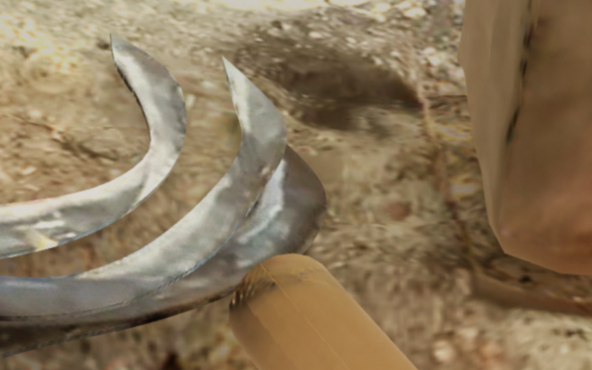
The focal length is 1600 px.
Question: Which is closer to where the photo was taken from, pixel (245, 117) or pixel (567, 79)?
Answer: pixel (567, 79)

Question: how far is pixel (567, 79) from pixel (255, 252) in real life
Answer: 136 millimetres

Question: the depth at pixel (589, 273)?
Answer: 599 millimetres

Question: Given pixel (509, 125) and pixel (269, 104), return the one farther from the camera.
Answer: pixel (269, 104)

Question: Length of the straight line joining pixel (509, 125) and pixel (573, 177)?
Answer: 33 millimetres

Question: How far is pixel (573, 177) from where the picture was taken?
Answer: 577 millimetres

